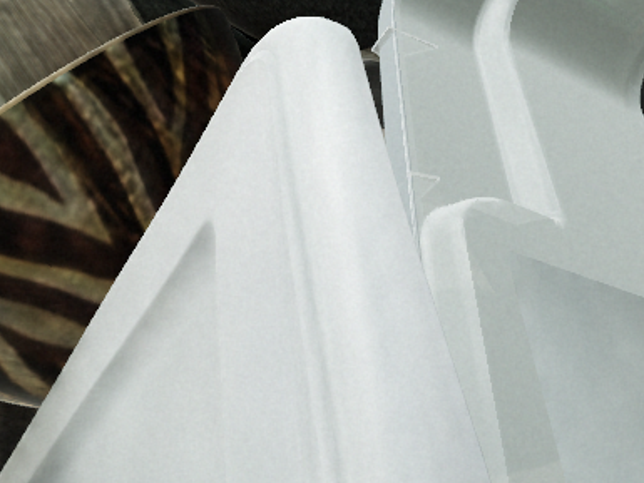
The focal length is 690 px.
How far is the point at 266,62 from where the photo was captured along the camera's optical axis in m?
0.19

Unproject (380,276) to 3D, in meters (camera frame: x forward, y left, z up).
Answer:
(0.129, -0.011, -0.007)

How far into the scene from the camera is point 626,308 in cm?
17.4

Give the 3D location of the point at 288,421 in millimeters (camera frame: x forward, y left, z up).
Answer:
(129, 6, -34)

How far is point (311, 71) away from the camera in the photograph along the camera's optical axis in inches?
6.86

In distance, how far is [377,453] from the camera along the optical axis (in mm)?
108

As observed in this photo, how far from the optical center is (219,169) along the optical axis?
0.677ft

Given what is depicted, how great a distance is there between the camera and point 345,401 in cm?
11.7

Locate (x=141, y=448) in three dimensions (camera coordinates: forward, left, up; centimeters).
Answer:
(23.5, 6.0, -6.9)

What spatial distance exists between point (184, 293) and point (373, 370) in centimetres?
12.1

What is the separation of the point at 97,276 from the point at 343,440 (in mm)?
265

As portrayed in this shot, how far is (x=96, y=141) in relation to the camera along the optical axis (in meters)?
0.33

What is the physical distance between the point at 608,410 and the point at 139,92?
10.85 inches

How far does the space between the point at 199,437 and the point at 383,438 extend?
0.305ft

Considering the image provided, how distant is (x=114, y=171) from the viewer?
0.34m

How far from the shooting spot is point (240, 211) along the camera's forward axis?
0.588 ft
